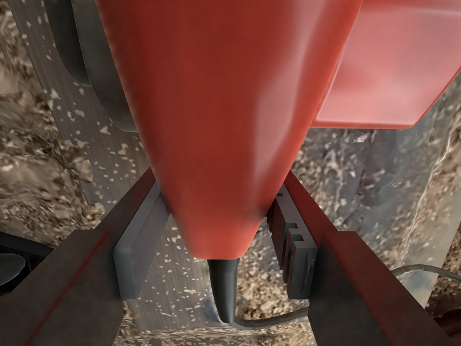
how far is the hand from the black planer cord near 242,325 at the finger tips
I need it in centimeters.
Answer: Distance is 11.2cm.
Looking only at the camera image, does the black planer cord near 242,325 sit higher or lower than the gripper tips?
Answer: The black planer cord near 242,325 is lower in the camera image.
